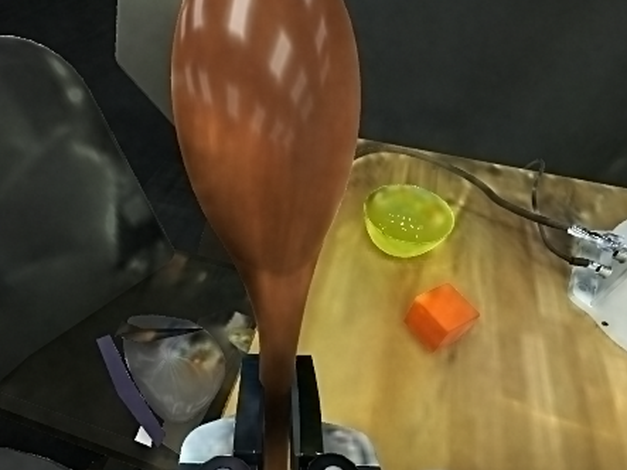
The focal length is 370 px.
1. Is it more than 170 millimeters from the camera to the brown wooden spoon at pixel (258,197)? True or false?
false
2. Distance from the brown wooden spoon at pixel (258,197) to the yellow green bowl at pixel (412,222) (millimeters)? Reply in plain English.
The distance of the yellow green bowl at pixel (412,222) from the brown wooden spoon at pixel (258,197) is about 539 millimeters.
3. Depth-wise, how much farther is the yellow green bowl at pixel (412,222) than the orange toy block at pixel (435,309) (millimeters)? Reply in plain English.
In this image, the yellow green bowl at pixel (412,222) is behind the orange toy block at pixel (435,309) by roughly 164 millimeters.
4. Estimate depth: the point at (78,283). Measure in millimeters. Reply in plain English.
From the viewpoint of this photo, the point at (78,283) is 641 millimeters away.
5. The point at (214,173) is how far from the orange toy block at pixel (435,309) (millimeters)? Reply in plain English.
The distance from the orange toy block at pixel (435,309) to the point at (214,173) is 397 millimeters.
